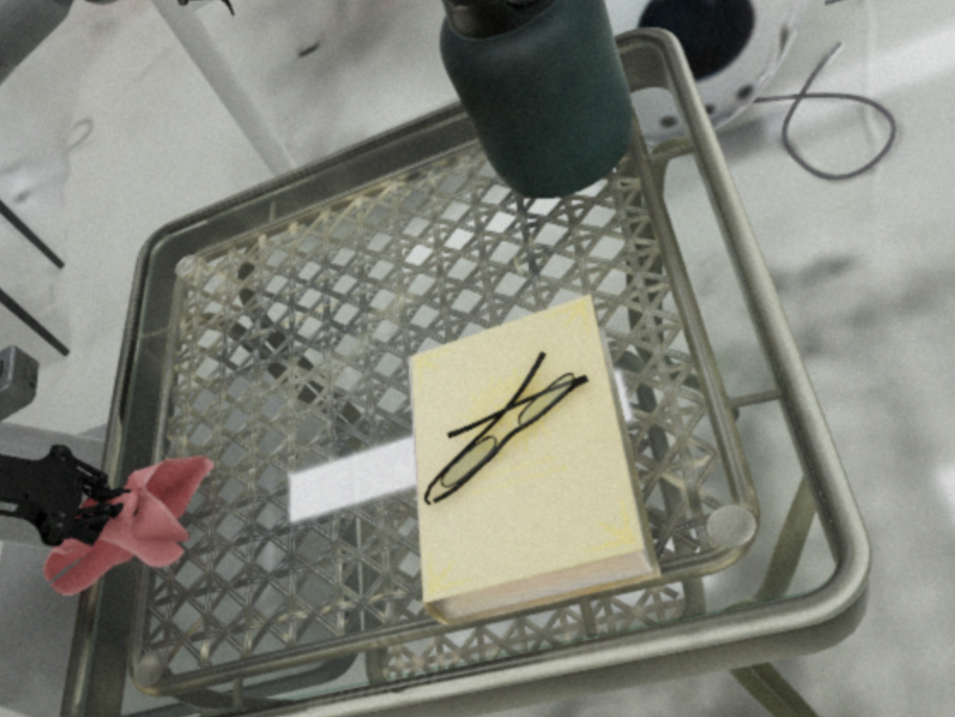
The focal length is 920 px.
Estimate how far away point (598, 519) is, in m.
0.608
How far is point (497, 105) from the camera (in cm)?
76.1
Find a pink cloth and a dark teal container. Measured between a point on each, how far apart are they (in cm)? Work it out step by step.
Pink cloth: at (156, 505), depth ≈ 79.4 cm
Dark teal container: at (548, 50), depth ≈ 71.8 cm
Offset across the image ≈ 48.6 cm
Depth offset = 79.4 - 71.8 = 7.6 cm
Straight-line distance = √(offset across the image² + depth offset²) = √(48.6² + 7.6²) = 49.2 cm
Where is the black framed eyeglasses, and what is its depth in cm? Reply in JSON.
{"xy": [474, 462], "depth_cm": 65.8}
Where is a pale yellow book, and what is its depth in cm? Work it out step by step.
Location: (490, 555)
Opposite edges: (416, 484), (628, 435)
Span in the image = √((628 - 416)² + (484 - 435)²) = 218 px
Physical span ≈ 16.2 cm
Distance from the camera = focal length × physical span / span in the image = 920 × 16.2 / 218 = 68.4 cm
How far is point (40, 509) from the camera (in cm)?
73.9
